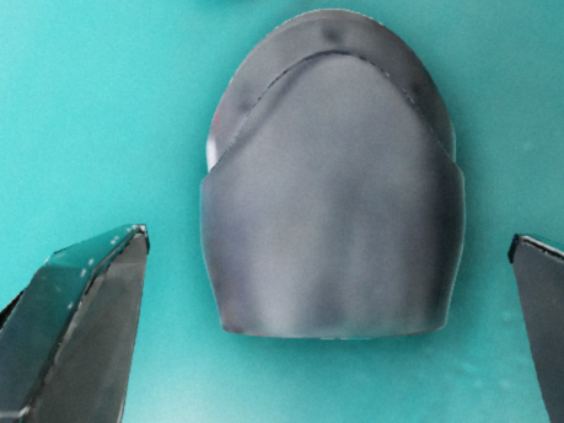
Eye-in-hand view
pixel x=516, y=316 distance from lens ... 5 inches.
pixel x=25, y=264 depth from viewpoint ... 5 inches.
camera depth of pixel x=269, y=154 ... 4 inches.
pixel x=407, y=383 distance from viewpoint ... 5 inches.
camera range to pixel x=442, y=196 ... 4 inches.
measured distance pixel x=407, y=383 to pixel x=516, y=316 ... 1 inch.
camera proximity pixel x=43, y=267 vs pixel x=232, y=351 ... Pixel x=43, y=267.
